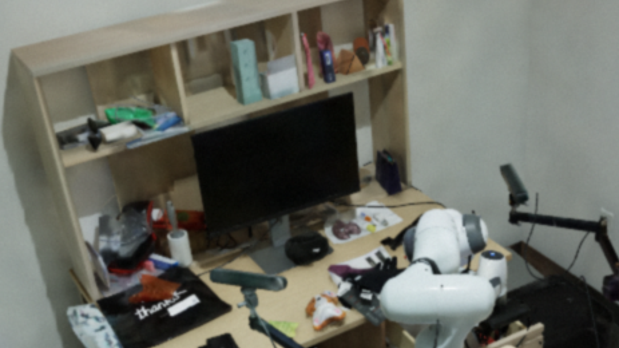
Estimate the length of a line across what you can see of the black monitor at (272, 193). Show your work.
Actual span: about 53.0 cm
Endpoints: (204, 212), (358, 171)
Span in pixels = sqrt((358 - 204)^2 + (212 - 171)^2) = 159 px
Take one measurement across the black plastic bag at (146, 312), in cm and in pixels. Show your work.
Actual span: about 42.2 cm
Endpoints: (79, 339), (211, 288)
Span in pixels = sqrt((211 - 79)^2 + (339 - 288)^2) = 142 px
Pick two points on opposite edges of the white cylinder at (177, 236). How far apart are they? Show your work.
Actual span: about 22.9 cm
Endpoints: (170, 200), (183, 267)
Span in pixels = sqrt((183 - 170)^2 + (267 - 200)^2) = 68 px
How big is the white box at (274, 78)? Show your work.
Actual span: about 12.0 cm
Endpoints: (260, 83), (296, 72)
Span in pixels = sqrt((296 - 260)^2 + (83 - 72)^2) = 38 px
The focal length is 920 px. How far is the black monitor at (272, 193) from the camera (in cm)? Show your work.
Distance = focal length * actual span / span in pixels = 920 * 53.0 / 159 = 306.7 cm
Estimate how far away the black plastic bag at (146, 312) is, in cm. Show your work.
Distance = focal length * actual span / span in pixels = 920 * 42.2 / 142 = 273.4 cm
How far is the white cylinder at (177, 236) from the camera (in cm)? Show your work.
Distance = focal length * actual span / span in pixels = 920 * 22.9 / 68 = 309.8 cm
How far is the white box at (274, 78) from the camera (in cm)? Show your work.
Distance = focal length * actual span / span in pixels = 920 * 12.0 / 38 = 290.5 cm
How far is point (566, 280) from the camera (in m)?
3.781
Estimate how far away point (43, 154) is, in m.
2.792
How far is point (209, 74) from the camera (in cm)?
300.5
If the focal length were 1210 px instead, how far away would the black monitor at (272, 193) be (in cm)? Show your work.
Distance = focal length * actual span / span in pixels = 1210 * 53.0 / 159 = 403.3 cm
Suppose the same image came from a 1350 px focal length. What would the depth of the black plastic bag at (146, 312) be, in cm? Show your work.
Distance = focal length * actual span / span in pixels = 1350 * 42.2 / 142 = 401.2 cm
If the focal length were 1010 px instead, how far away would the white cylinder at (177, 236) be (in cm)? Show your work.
Distance = focal length * actual span / span in pixels = 1010 * 22.9 / 68 = 340.1 cm
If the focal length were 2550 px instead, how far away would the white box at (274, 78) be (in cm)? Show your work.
Distance = focal length * actual span / span in pixels = 2550 * 12.0 / 38 = 805.3 cm
